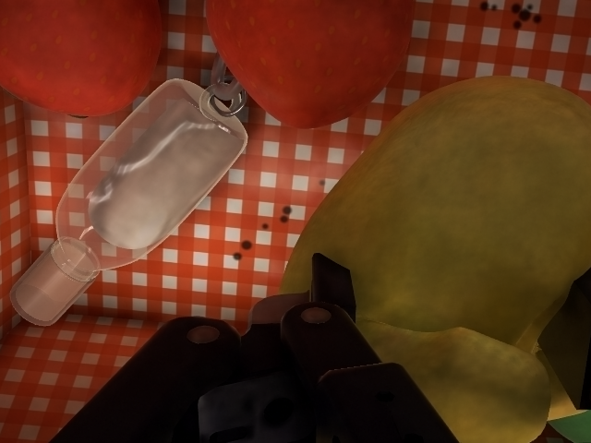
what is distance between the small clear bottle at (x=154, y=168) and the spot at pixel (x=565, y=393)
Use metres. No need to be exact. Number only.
0.13

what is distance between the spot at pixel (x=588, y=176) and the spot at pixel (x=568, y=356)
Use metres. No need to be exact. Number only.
0.03

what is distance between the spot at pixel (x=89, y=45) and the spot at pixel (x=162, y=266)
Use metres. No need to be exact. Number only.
0.10

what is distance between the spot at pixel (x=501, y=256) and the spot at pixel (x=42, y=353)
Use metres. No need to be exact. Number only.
0.17

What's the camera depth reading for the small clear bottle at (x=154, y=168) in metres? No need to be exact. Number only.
0.23

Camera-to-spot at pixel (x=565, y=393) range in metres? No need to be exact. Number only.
0.16

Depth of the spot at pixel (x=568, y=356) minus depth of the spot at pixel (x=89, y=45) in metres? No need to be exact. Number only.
-0.04

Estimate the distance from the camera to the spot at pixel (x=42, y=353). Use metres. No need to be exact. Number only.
0.25

